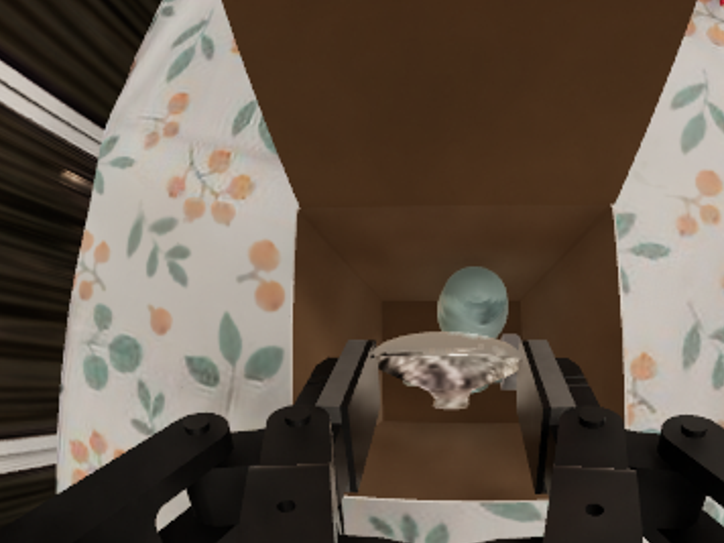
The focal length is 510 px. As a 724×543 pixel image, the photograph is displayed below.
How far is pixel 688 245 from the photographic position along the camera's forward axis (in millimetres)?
302

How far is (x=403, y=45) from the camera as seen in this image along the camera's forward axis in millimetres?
95

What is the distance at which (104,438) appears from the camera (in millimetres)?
384

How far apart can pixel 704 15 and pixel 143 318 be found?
52.6 centimetres

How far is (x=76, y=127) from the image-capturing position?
29.83 inches

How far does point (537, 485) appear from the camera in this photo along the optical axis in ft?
0.316

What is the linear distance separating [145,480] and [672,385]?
32.7 cm

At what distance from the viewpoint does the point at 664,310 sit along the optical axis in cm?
30.0

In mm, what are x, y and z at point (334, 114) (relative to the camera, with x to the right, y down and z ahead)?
(-7, -36, 115)

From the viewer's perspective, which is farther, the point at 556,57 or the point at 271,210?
the point at 271,210

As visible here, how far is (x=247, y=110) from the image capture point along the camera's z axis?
0.395 m

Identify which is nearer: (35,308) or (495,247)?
(495,247)

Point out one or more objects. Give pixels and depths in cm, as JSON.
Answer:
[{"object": "silver spoon", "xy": [415, 360], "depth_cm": 14.8}]

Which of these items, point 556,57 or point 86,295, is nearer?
point 556,57

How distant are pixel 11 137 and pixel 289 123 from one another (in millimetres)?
751

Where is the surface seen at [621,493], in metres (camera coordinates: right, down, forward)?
(0.033, 0.030, 0.057)

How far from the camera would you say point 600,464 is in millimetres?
70

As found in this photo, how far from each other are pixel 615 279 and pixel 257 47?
11.1 centimetres
